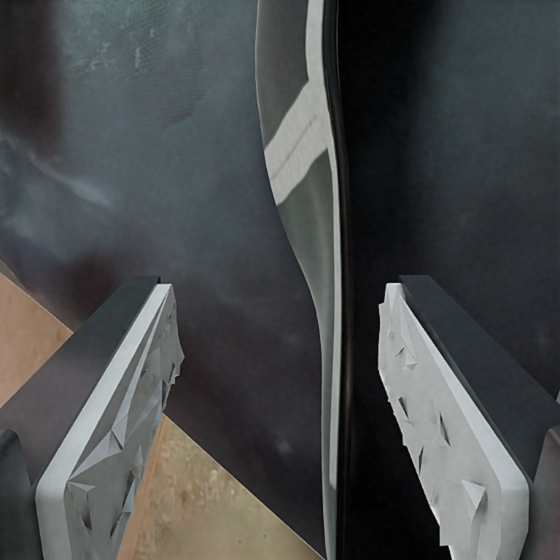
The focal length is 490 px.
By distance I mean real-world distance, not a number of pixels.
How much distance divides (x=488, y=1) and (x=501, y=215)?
5.3cm

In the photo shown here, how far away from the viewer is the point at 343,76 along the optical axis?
5.61 inches

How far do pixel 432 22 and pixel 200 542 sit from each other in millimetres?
1404

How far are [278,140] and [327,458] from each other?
8.5 cm

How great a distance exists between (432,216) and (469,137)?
2.2cm

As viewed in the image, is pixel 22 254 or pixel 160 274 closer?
pixel 160 274

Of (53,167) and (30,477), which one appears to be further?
(53,167)

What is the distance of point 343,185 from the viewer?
0.305 ft

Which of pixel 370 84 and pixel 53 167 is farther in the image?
pixel 53 167

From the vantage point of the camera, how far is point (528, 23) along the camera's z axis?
115 mm

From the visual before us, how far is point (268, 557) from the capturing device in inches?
45.47

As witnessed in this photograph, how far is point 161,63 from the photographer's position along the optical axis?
0.181 m

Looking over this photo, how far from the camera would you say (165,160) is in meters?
0.183

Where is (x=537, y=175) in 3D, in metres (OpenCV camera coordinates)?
(0.062, -0.025, 0.117)

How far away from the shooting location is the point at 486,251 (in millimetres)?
124

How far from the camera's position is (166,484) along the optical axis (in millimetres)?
1345

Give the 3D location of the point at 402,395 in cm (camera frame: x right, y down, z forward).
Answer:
(1.5, 1.4, 6.1)
